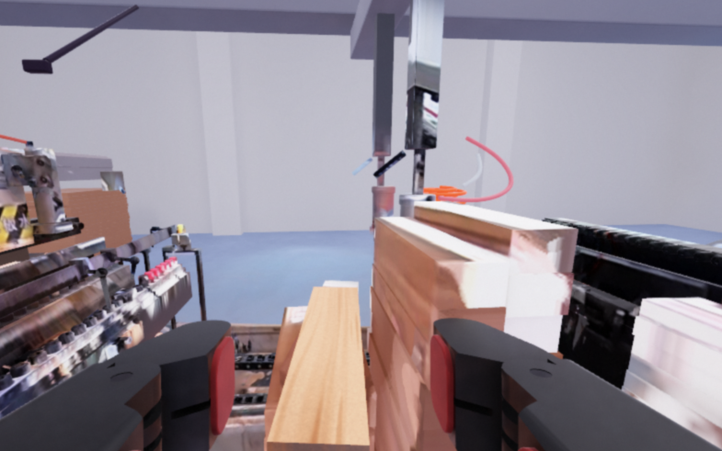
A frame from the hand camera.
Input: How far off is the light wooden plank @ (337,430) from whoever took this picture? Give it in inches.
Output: 5.1
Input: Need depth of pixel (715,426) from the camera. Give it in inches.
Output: 15.4
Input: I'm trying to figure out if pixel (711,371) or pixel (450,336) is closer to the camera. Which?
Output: pixel (450,336)
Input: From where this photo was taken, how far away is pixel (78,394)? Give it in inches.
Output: 3.0
